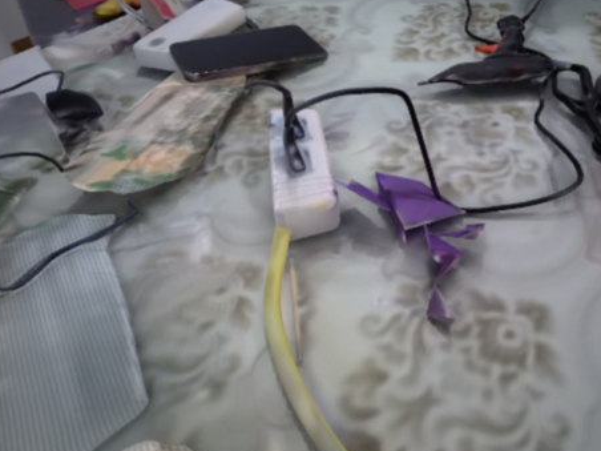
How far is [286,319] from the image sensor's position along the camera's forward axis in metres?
0.361

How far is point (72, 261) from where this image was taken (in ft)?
1.381

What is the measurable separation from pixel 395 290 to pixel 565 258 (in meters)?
0.128

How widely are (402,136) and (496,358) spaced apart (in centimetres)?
23.1

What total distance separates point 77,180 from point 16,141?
0.382ft

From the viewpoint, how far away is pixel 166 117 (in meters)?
0.501

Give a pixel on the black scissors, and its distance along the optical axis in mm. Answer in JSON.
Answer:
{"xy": [597, 95], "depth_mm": 445}

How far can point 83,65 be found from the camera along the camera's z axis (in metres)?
0.658

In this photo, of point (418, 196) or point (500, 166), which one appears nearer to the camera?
point (418, 196)

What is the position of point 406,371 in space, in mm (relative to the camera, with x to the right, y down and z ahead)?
(70, 96, 322)

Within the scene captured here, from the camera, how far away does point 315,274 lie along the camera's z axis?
0.382 meters

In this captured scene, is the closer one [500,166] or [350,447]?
[350,447]

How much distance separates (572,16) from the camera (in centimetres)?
55.0

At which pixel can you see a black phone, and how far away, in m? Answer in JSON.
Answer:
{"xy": [263, 47], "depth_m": 0.569}

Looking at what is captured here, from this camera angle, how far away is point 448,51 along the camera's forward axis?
1.788 feet

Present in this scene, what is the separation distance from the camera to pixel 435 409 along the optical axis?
30.4 cm

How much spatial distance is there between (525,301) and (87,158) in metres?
0.398

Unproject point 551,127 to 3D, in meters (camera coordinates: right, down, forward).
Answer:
(0.236, -0.093, 0.440)

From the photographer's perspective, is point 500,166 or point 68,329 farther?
point 500,166
